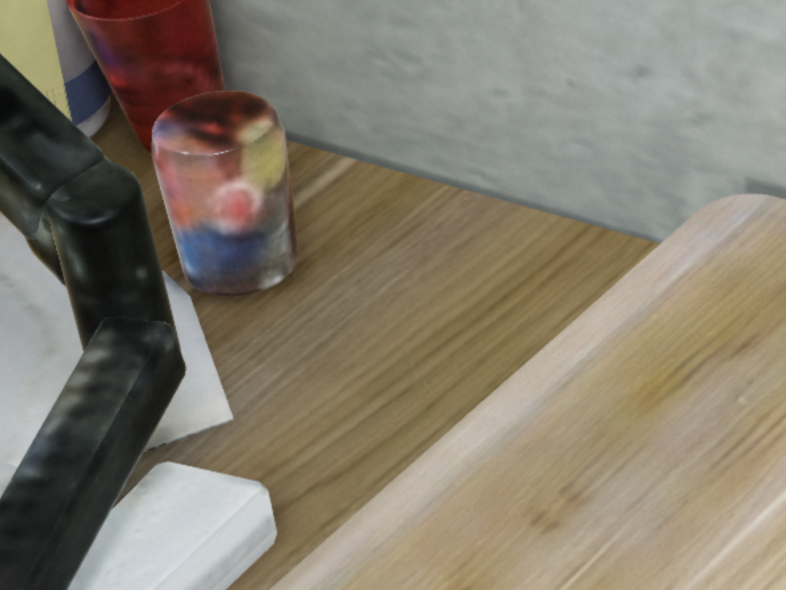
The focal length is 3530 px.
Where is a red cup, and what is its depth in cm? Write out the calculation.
Position in the image: (143, 47)
Edges: (101, 68), (211, 10)
Span in the image = sqrt((211 - 101)**2 + (68 - 10)**2) = 124 px
Real span ~ 7.0 cm
Depth = focal length * real span / span in the image = 3530 * 7.0 / 124 = 199.3 cm
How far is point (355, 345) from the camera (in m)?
1.862
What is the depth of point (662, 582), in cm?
158.7
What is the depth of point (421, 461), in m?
1.678
